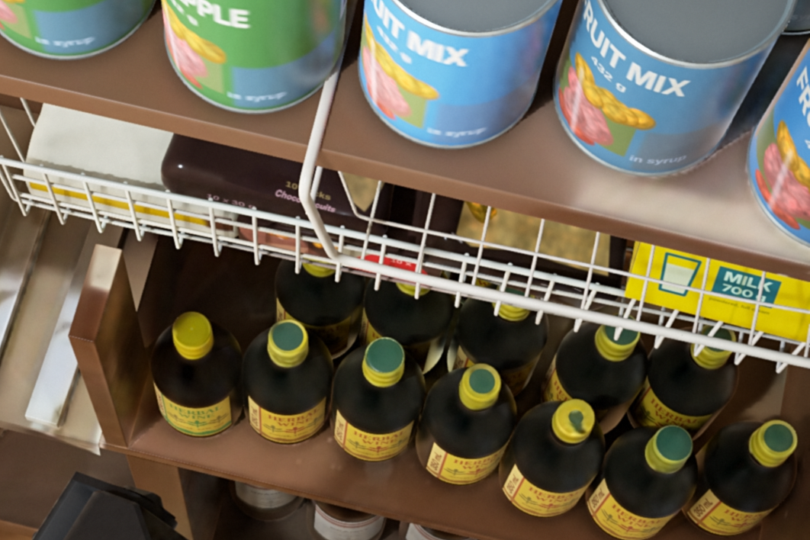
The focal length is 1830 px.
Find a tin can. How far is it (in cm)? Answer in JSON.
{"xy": [632, 110], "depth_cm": 76.8}
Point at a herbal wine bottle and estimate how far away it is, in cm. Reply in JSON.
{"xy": [277, 359], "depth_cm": 127.3}
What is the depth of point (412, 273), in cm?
92.9
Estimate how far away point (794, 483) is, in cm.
131.9
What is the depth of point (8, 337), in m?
1.44
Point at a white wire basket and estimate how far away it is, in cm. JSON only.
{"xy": [423, 278], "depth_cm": 92.9}
